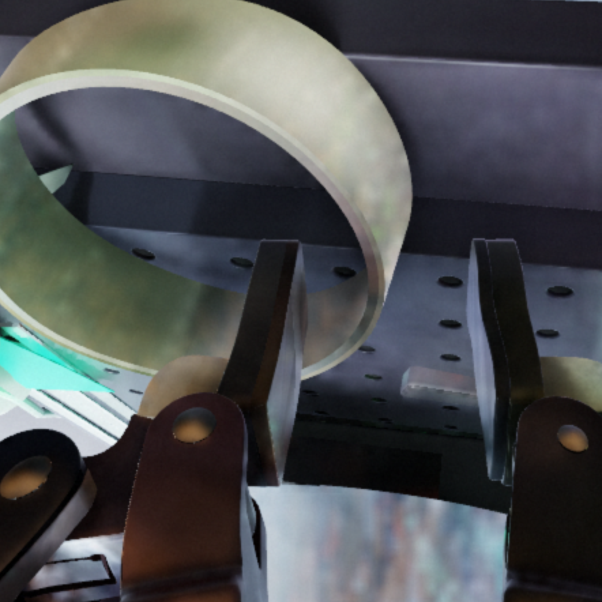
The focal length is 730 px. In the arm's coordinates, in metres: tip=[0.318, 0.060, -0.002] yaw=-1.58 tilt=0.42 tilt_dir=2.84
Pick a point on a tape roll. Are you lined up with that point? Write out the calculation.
Tape roll: pixel (10, 233)
Going straight down, the gripper lands at: (403, 191)
Offset right in the picture ≈ -0.080 m
Offset up in the picture ≈ -0.011 m
Picture right, in the arm's axes = (cos(yaw), sin(yaw)) = (cos(-1.58), sin(-1.58)) = (-0.009, -1.000)
Picture up, in the arm's axes = (-sin(yaw), cos(yaw)) = (1.000, -0.009)
Move = offset right × picture right + offset up × picture up = -0.080 × (-0.009, -1.000) + (-0.011) × (1.000, -0.009) = (-0.010, 0.080) m
New position = tip + move = (0.318, 0.060) + (-0.010, 0.080) = (0.308, 0.140) m
Distance to move = √((-0.010)² + 0.080²) = 0.081 m
Lined up (within 0.02 m)? 0.081 ≥ 0.02, so no
